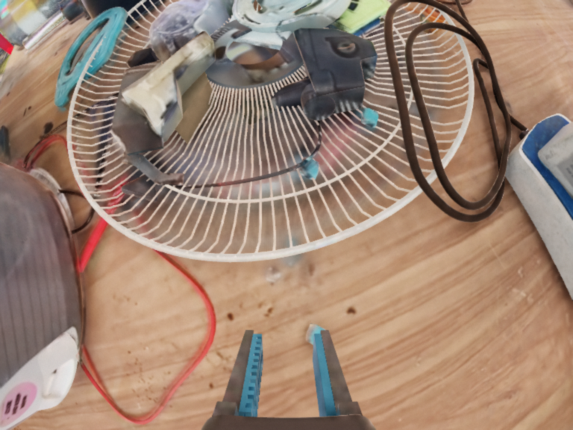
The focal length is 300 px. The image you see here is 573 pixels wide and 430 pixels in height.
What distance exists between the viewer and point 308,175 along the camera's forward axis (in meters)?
0.184

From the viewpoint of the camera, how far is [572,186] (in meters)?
0.131

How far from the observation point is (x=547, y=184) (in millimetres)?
145

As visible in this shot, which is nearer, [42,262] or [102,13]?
[42,262]

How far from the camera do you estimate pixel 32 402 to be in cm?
10.8

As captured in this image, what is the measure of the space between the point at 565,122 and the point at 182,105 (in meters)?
0.303

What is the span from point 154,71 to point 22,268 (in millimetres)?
148

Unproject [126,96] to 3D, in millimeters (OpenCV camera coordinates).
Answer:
(-104, -77, 162)

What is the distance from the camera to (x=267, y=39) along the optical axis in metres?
0.209

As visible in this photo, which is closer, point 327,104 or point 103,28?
point 327,104

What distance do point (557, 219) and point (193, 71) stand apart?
272mm

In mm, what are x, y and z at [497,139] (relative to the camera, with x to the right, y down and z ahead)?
(160, -57, 179)

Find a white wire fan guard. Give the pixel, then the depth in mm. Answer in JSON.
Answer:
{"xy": [222, 76], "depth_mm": 199}

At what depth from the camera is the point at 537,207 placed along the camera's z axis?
155 mm

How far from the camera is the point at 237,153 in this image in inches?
7.82

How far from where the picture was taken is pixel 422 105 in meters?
0.142

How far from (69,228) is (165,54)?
0.562 feet

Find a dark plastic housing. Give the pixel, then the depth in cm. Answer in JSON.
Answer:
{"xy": [336, 89], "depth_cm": 17.9}

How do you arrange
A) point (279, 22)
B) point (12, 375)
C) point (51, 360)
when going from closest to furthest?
point (12, 375) < point (51, 360) < point (279, 22)
